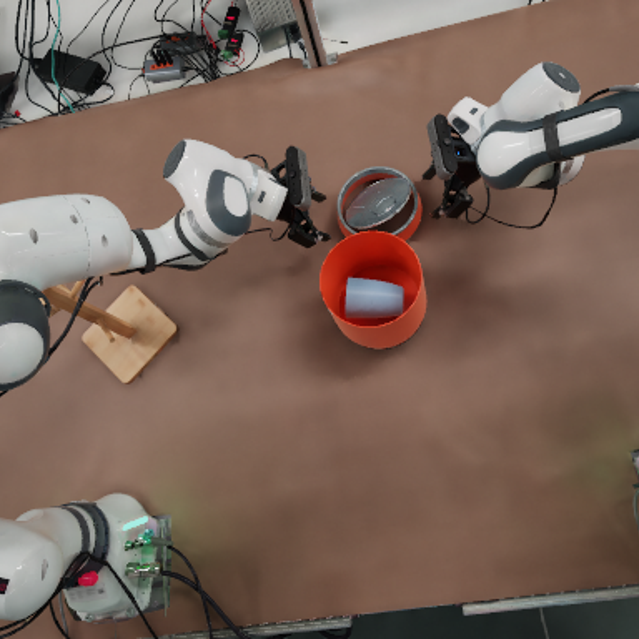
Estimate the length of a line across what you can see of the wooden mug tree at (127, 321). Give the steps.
Real span ≈ 16.2 cm
Endpoints: (95, 354), (150, 299)
Span in pixels = sqrt((150 - 95)^2 + (354 - 299)^2) = 78 px
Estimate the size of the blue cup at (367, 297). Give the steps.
Real span ≈ 10.9 cm
Endpoints: (346, 297), (404, 297)
Span in pixels = 404 - 346 = 58 px
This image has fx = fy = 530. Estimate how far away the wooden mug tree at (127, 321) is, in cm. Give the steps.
Distance from the camera = focal length * real span / span in pixels = 530 * 16.2 / 78 = 110.1 cm
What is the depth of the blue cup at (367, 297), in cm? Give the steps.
Distance from the camera = focal length * real span / span in pixels = 530 * 10.9 / 58 = 99.6 cm
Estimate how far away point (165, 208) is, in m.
1.213
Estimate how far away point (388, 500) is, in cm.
96.4
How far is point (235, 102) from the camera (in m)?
1.266
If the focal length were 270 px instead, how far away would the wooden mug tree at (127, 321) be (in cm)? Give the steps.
Distance from the camera = focal length * real span / span in pixels = 270 * 16.2 / 78 = 56.1 cm
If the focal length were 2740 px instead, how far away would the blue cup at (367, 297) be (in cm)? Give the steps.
Distance from the camera = focal length * real span / span in pixels = 2740 * 10.9 / 58 = 514.9 cm
